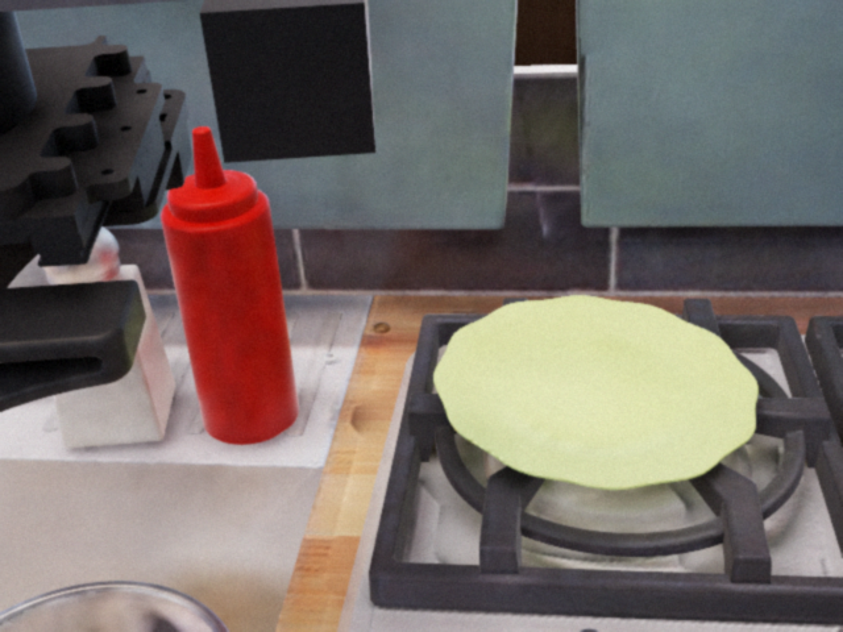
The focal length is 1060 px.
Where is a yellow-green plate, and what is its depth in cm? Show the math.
Pixel: (625, 415)
Endpoints: (434, 369), (756, 416)
Size in the image = √((756 − 434)² + (416 − 369)²) = 325 px
True size ≈ 9.7 cm
Distance = focal length × true size ÷ size in the image = 1060 × 9.7 ÷ 325 = 31.6 cm
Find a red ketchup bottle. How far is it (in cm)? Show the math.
Pixel: (241, 315)
Endpoints: (197, 127), (262, 442)
Size in the image = √((262 − 197)² + (442 − 127)²) = 322 px
True size ≈ 11.1 cm
Distance = focal length × true size ÷ size in the image = 1060 × 11.1 ÷ 322 = 36.5 cm
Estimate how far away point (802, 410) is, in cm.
31.7
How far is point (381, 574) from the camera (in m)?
0.28
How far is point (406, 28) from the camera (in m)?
0.35
